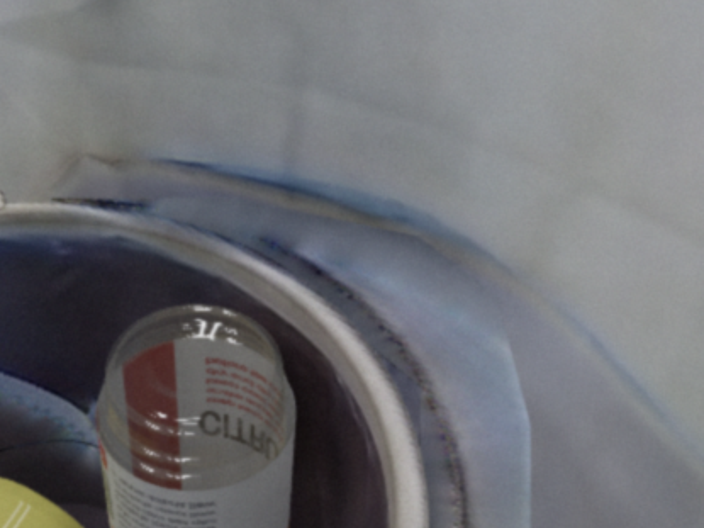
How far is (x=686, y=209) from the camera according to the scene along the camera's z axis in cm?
31.5

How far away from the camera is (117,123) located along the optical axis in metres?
0.412

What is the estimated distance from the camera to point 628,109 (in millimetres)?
311

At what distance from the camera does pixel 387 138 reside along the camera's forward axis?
1.231 feet

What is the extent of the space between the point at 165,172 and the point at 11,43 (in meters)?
0.080

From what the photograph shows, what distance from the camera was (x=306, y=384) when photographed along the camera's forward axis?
368mm

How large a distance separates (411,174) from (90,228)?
121mm

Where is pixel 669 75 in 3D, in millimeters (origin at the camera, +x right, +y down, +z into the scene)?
(87, -52, 295)

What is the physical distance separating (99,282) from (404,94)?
139 mm

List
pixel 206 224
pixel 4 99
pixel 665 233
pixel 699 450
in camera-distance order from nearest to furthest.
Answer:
pixel 665 233, pixel 699 450, pixel 206 224, pixel 4 99

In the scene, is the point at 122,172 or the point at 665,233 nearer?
the point at 665,233

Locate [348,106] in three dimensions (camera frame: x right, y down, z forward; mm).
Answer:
(-1, -56, 372)

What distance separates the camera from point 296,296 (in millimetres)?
358

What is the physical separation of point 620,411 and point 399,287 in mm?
88

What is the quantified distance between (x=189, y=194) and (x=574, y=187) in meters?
0.161

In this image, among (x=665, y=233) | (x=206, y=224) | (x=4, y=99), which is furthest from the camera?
(x=4, y=99)

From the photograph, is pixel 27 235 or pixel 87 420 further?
pixel 87 420

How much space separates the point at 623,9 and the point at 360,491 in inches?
6.60

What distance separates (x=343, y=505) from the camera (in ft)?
1.179

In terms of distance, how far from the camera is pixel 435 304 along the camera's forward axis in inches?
14.51

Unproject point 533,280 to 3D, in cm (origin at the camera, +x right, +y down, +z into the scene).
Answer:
(6.4, 0.6, 37.6)

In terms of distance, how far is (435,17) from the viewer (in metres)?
0.333
